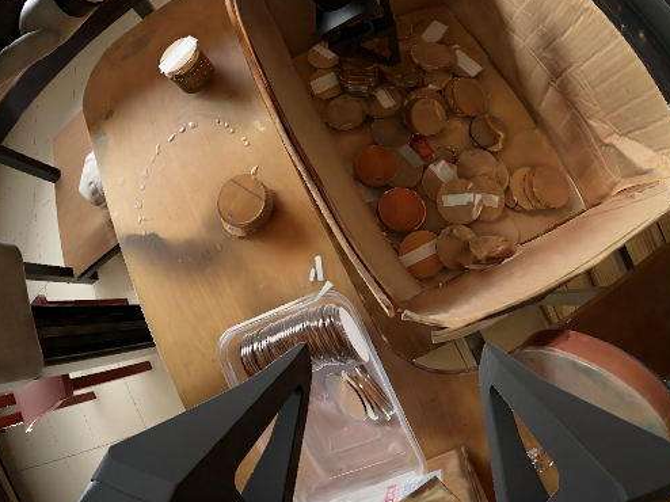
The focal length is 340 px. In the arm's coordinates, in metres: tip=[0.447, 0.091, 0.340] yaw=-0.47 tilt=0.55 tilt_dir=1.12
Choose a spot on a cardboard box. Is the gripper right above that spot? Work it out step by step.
Cardboard box: pixel (511, 0)
Spot straight below the gripper: (395, 312)
Gap right in the image ≈ 0.127 m
Gap up in the image ≈ 0.322 m
Image right, in the arm's axes = (cos(yaw), sin(yaw)) = (cos(-0.47), sin(-0.47)) = (0.892, -0.453)
Image up, in the arm's axes = (-sin(yaw), cos(yaw)) = (0.453, 0.892)
Move = gap right × image right + gap up × image up = 0.127 × (0.892, -0.453) + 0.322 × (0.453, 0.892) = (0.259, 0.230) m
Target = tip + move = (0.447, 0.091) + (0.259, 0.230) = (0.706, 0.321) m
Length of the move = √(0.259² + 0.230²) = 0.346 m
Lined up (within 0.02 m)? 0.346 ≥ 0.02, so no
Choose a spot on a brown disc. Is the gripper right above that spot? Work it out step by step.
Brown disc: pixel (449, 248)
Spot straight below the gripper: (395, 312)
Gap right in the image ≈ 0.056 m
Gap up in the image ≈ 0.067 m
Image right, in the arm's axes = (cos(yaw), sin(yaw)) = (cos(-0.47), sin(-0.47)) = (0.892, -0.453)
Image up, in the arm's axes = (-sin(yaw), cos(yaw)) = (0.453, 0.892)
Move = gap right × image right + gap up × image up = 0.056 × (0.892, -0.453) + 0.067 × (0.453, 0.892) = (0.080, 0.034) m
Target = tip + move = (0.447, 0.091) + (0.080, 0.034) = (0.527, 0.125) m
Length of the move = √(0.080² + 0.034²) = 0.087 m
Lined up (within 0.02 m)? 0.087 ≥ 0.02, so no
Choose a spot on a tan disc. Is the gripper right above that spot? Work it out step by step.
Tan disc: pixel (551, 178)
Spot straight below the gripper: (395, 312)
Gap right in the image ≈ 0.181 m
Gap up in the image ≈ 0.149 m
Image right, in the arm's axes = (cos(yaw), sin(yaw)) = (cos(-0.47), sin(-0.47)) = (0.892, -0.453)
Image up, in the arm's axes = (-sin(yaw), cos(yaw)) = (0.453, 0.892)
Move = gap right × image right + gap up × image up = 0.181 × (0.892, -0.453) + 0.149 × (0.453, 0.892) = (0.229, 0.051) m
Target = tip + move = (0.447, 0.091) + (0.229, 0.051) = (0.676, 0.142) m
Length of the move = √(0.229² + 0.051²) = 0.235 m
Lined up (within 0.02 m)? 0.235 ≥ 0.02, so no
